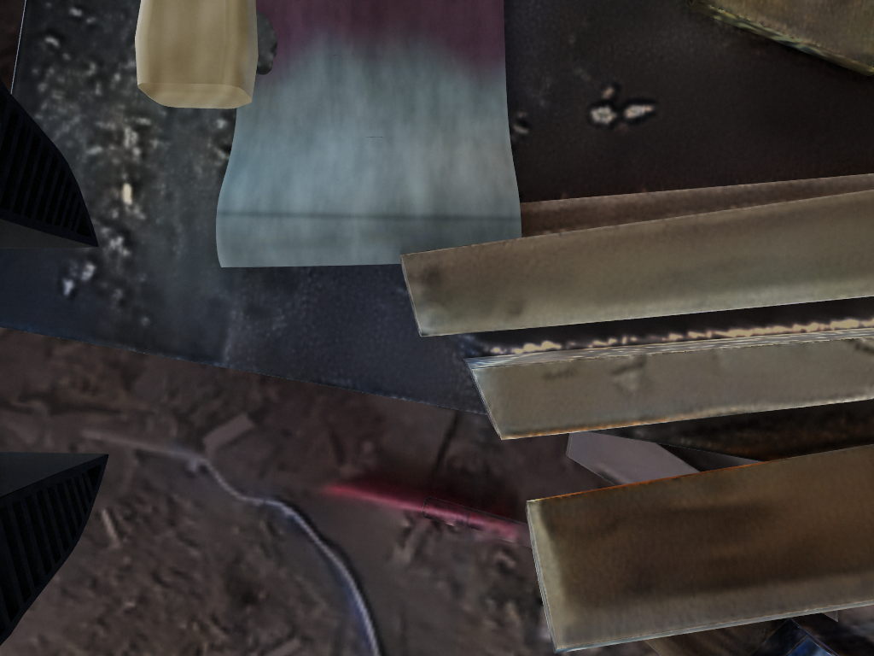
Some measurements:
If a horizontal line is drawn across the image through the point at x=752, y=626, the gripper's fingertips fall above it.
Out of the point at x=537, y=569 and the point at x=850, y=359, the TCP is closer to the point at x=537, y=569.
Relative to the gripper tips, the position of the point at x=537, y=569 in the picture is lower.
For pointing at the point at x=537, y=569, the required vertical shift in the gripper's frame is down.
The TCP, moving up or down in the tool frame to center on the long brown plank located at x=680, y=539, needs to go 64 millimeters down.
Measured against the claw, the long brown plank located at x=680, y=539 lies right.
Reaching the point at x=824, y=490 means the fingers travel 189 millimeters right, 49 millimeters down and 146 millimeters forward.
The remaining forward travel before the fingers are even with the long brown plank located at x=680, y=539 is 135 millimeters.
